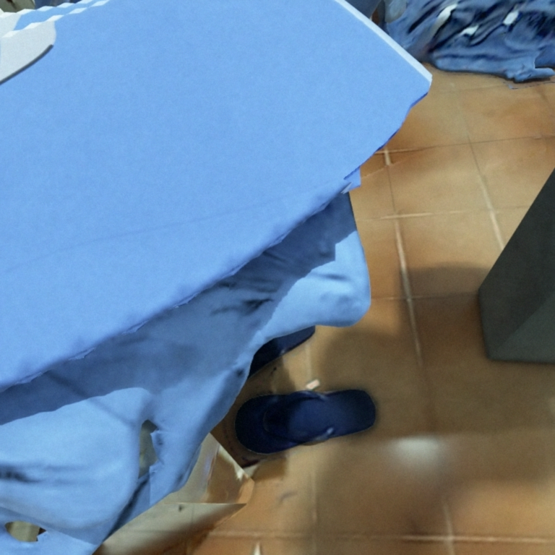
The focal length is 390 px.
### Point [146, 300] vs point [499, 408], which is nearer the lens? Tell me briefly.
That's point [146, 300].

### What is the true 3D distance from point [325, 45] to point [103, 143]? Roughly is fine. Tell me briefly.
15 centimetres

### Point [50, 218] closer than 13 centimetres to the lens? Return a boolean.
false

